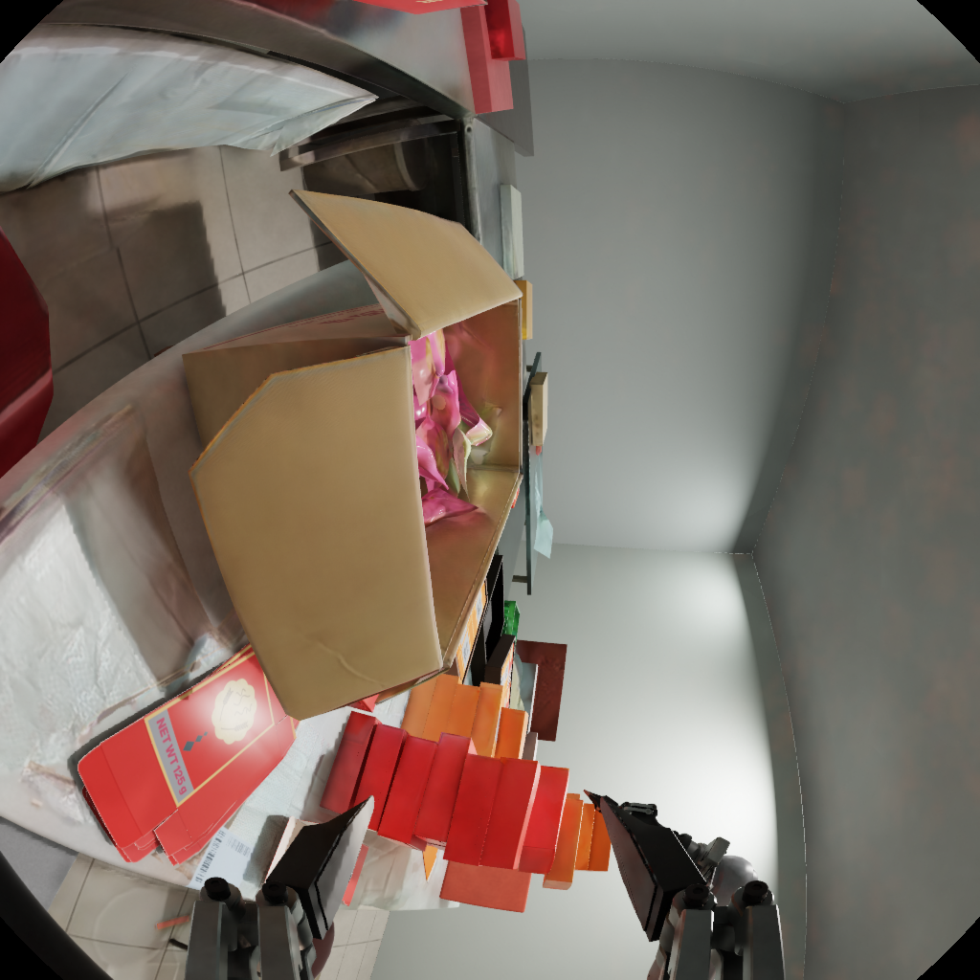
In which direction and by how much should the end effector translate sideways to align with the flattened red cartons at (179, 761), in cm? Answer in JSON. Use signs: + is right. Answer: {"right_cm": -24.8}
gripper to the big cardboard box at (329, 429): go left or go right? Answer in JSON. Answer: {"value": "left"}
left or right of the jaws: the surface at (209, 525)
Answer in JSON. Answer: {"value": "left"}
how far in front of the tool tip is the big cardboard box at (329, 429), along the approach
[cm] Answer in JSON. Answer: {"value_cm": 8.2}
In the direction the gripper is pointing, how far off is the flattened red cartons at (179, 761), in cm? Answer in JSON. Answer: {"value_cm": 13.7}
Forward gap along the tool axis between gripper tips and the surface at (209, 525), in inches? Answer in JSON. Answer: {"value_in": 2.7}
